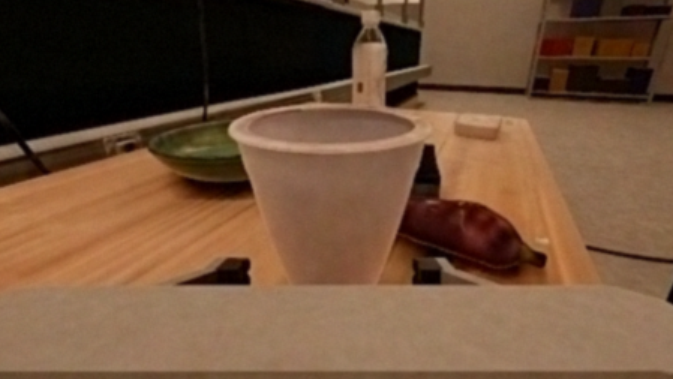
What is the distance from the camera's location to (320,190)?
13.0 cm

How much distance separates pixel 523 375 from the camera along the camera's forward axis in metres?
0.06

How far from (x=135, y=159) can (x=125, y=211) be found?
0.18m

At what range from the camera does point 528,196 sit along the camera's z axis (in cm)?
33.3

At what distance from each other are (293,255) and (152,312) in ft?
0.27

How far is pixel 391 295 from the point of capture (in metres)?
0.09

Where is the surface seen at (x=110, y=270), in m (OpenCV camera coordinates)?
(-0.166, 0.058, 0.238)

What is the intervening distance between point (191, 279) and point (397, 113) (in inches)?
5.44

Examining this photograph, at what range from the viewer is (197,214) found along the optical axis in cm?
31.0

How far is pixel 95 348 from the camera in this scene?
71mm

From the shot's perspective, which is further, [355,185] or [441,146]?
[441,146]

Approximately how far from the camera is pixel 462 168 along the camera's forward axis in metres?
0.41

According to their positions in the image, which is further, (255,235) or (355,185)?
(255,235)

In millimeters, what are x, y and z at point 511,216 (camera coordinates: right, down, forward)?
(174, 25, 297)

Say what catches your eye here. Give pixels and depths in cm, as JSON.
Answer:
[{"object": "translucent white cup", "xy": [314, 161], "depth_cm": 12.2}, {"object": "translucent bottle", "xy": [366, 68], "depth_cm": 52.1}, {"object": "off-white sponge", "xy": [487, 126], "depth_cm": 52.5}]

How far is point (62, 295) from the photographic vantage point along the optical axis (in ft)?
0.30

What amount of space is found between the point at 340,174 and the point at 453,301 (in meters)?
0.06

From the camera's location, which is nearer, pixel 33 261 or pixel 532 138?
pixel 33 261
